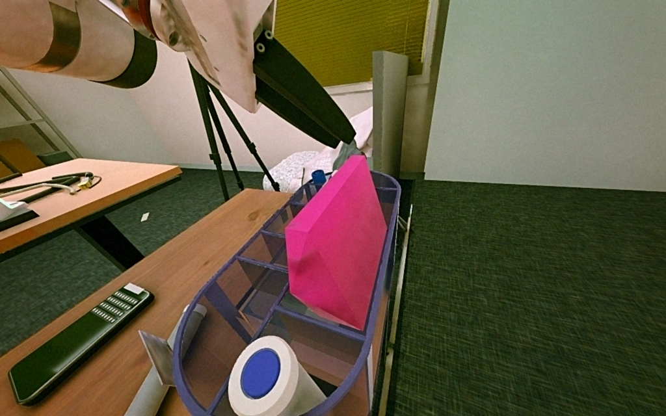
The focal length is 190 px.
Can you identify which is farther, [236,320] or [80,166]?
[80,166]

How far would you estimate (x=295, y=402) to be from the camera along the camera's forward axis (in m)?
0.069

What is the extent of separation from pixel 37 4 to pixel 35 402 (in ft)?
1.024

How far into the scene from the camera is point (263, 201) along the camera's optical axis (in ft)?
1.361

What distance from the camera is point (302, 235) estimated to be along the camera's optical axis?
0.087m

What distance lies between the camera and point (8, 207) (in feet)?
1.242

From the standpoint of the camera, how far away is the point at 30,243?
35.2cm

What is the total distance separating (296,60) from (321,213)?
0.122m

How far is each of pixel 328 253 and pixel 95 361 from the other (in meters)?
0.280

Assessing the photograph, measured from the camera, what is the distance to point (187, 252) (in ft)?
1.014

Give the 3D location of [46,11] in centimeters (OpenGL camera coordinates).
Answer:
(-20.4, 14.0, -13.8)

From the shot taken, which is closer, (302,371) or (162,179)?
(302,371)

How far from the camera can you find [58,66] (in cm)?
16.5

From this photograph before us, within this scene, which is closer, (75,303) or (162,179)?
(162,179)

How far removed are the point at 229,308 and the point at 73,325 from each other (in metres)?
0.233

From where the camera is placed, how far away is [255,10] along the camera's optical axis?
9.7 centimetres

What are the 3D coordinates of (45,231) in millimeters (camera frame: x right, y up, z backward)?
(-545, -45, -368)
